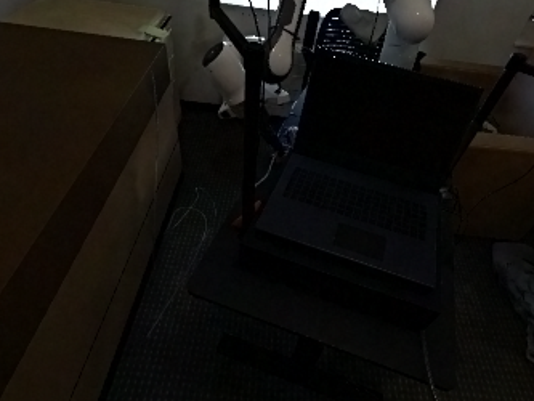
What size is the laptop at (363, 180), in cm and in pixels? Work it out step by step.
True span ~ 46.3 cm
Opposite edges: (343, 263), (393, 66)
Apparent span = sqrt((393 - 343)**2 + (263 - 66)**2) = 203 px
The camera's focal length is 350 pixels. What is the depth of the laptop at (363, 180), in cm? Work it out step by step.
Distance = focal length * true span / apparent span = 350 * 46.3 / 203 = 79.8 cm
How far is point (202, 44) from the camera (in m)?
2.048
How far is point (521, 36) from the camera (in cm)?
209.5
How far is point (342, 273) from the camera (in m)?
0.729
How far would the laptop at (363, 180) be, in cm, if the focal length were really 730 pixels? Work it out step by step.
Distance = focal length * true span / apparent span = 730 * 46.3 / 203 = 166.5 cm
